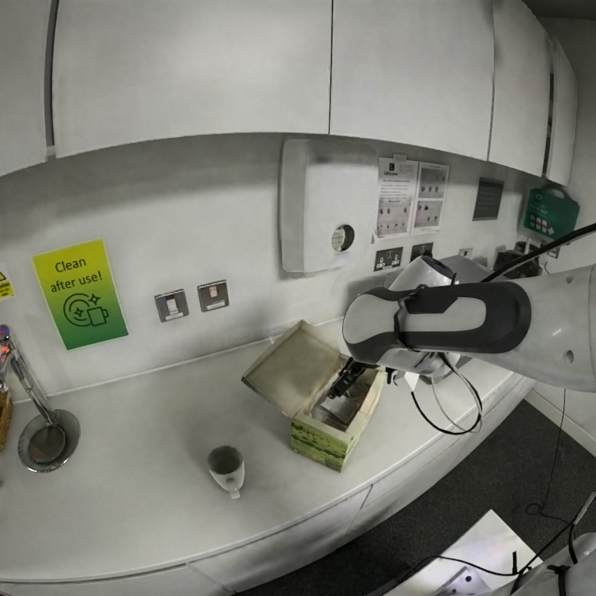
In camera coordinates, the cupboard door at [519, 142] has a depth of 78.6 centimeters.
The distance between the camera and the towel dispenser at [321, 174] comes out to 68.4 centimeters.
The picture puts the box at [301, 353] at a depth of 73.2 centimeters.
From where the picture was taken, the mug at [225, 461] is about 55.5 centimeters away.
